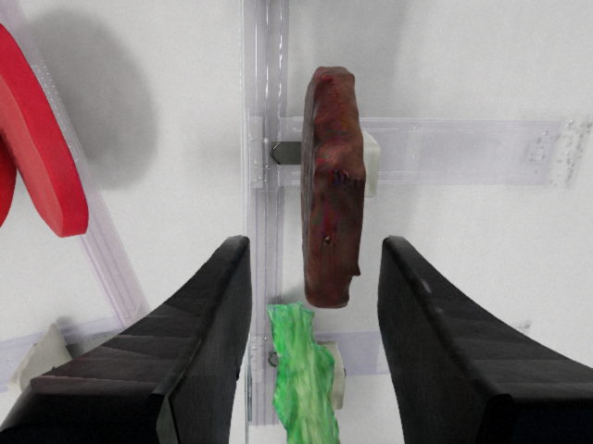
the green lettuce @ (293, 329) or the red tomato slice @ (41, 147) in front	the red tomato slice
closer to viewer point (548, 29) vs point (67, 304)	point (548, 29)
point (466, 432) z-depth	6 cm
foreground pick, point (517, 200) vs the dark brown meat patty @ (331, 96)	the dark brown meat patty @ (331, 96)
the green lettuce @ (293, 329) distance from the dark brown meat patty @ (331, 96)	14 cm
